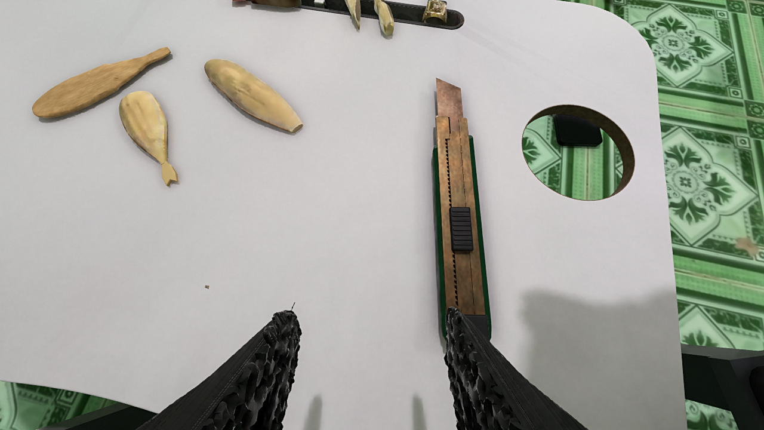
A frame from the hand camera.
Question: How far must the end effector travel sideways and vertically to aim directly at the carved pale wooden fish?
Answer: Left: 17.2 cm, up: 3.0 cm

Question: State the distance between the gripper fingertips and the flat brown wooden paddle at pixel 62,95.
Answer: About 29.9 cm

Question: In the wrist cam, what up/down offset separates the end effector's pointing axis from pixel 643,347?
Answer: Down: 7.0 cm

Question: Lateral offset direction of pixel 241,269 relative to the TCP: left or right?
Answer: Left

Question: How far off is the carved pale wooden fish from whoever took this picture?
Answer: About 21.5 cm

Question: find the forward offset of the utility knife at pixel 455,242 from the fingertips along the tool axis
Answer: About 7.8 cm

Question: how much further forward from the jaw tips to pixel 643,347
Answer: About 4.3 cm

